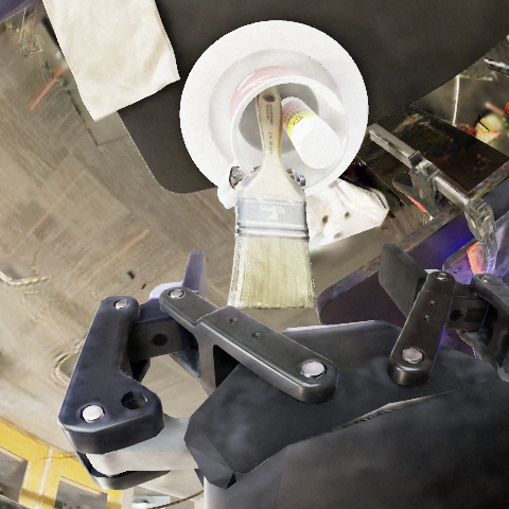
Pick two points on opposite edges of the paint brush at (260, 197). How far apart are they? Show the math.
Physical size ≈ 5.7 cm
Edge pixels: (235, 197), (306, 197)
Apparent size = 306 - 235 = 71 px
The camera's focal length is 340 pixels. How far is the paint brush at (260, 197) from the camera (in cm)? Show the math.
Depth = focal length · physical size / apparent size = 340 · 5.7 / 71 = 27.3 cm
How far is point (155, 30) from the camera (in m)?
0.285
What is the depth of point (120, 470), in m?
0.059
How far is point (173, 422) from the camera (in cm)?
6.8
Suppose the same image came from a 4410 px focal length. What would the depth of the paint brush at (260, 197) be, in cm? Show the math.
Depth = focal length · physical size / apparent size = 4410 · 5.7 / 71 = 354.0 cm
